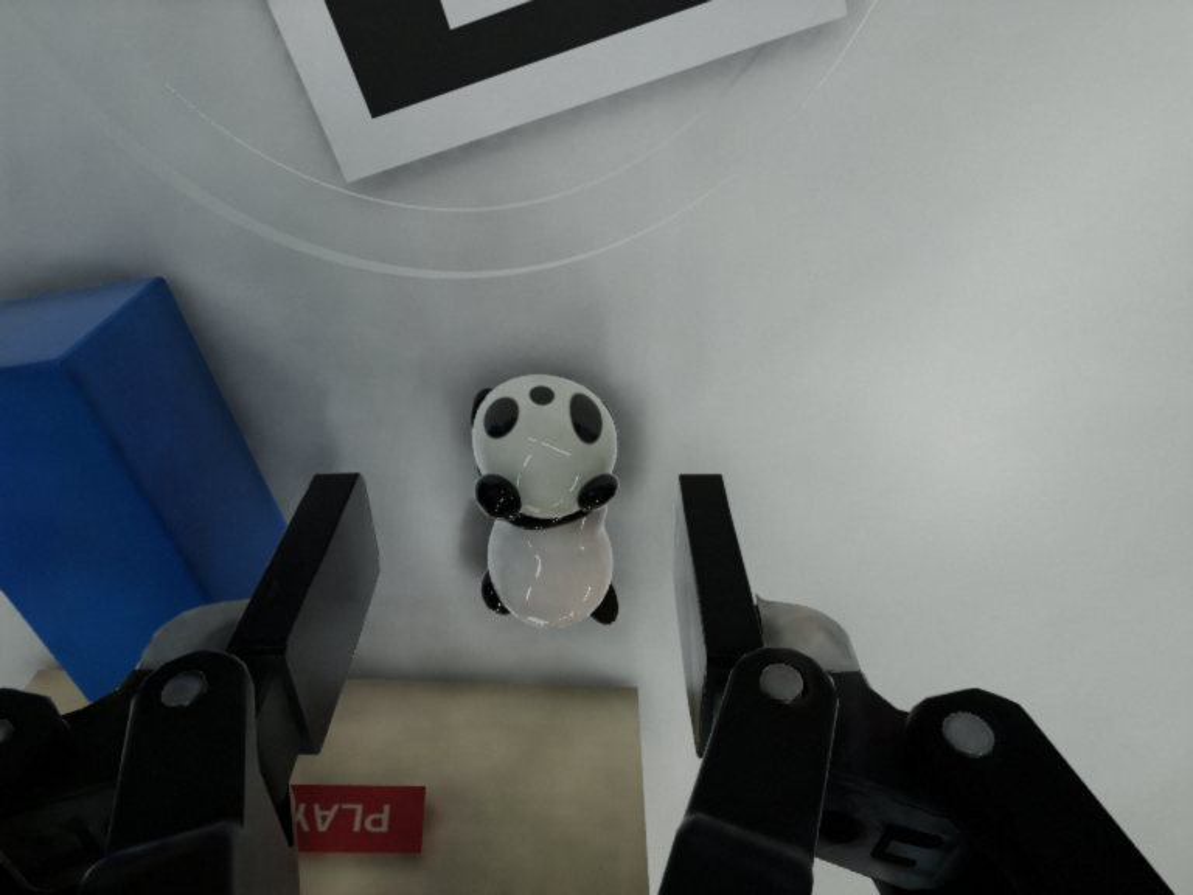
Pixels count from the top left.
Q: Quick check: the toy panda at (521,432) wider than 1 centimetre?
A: Yes
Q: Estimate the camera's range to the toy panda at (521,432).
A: Relative to the camera, the toy panda at (521,432) sits at a depth of 11.8 centimetres.
